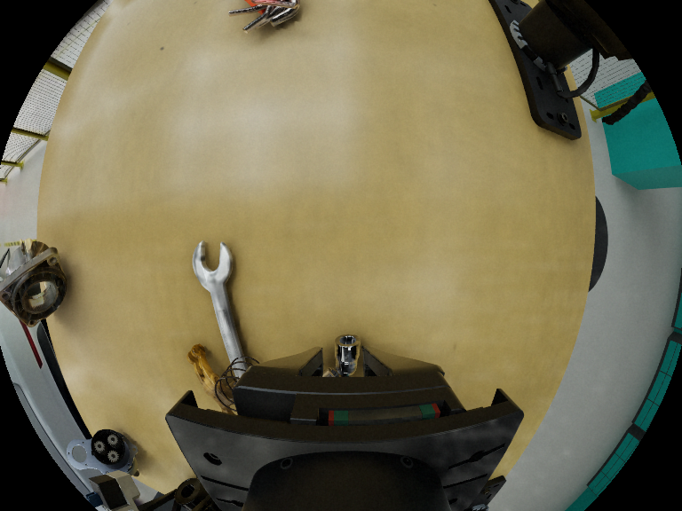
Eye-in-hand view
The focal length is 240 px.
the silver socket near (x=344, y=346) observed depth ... 14.1 cm
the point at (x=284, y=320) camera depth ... 15.5 cm
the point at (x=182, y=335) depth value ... 15.6 cm
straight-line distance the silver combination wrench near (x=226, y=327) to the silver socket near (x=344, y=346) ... 8.1 cm
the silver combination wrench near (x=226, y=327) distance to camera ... 14.7 cm
